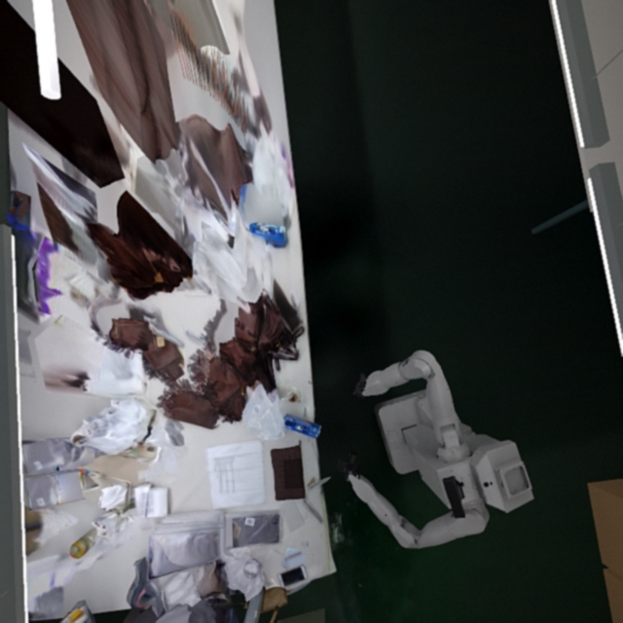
Please estimate how far point (377, 414) lies from the blue tape dispenser near (314, 430). Answer: 0.85m
Need the closer of point (439, 462) and the blue tape dispenser near (314, 430) to the camera. Answer: point (439, 462)
Judge whether the brown pleated bag near (281, 464) lies more than 4m away from the camera. Return a boolean. Answer: false
